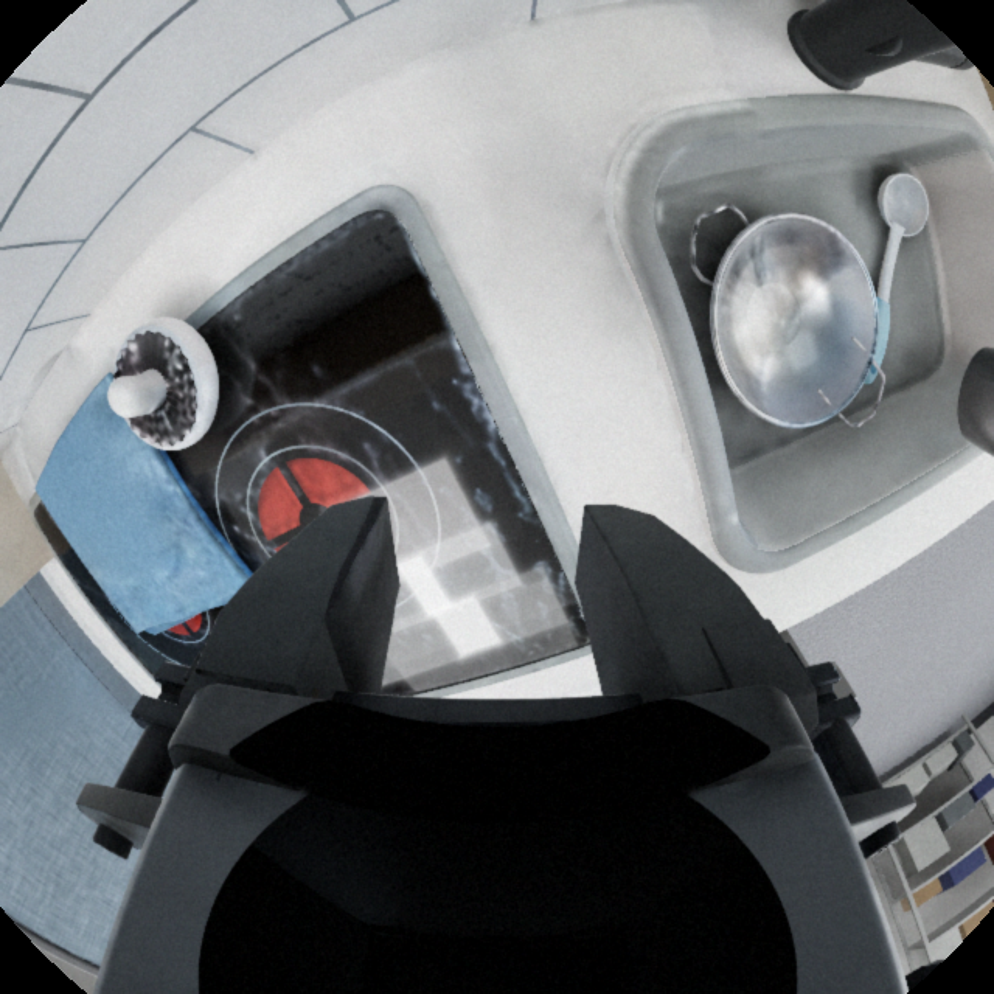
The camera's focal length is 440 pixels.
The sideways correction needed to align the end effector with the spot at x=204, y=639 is 15.2cm to the left.
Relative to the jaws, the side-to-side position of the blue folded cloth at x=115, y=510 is 16.8cm to the left.
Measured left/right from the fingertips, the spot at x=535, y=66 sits 1.3cm to the right.
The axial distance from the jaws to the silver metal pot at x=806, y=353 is 12.1cm.
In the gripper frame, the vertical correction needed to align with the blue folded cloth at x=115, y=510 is 2.2cm down.
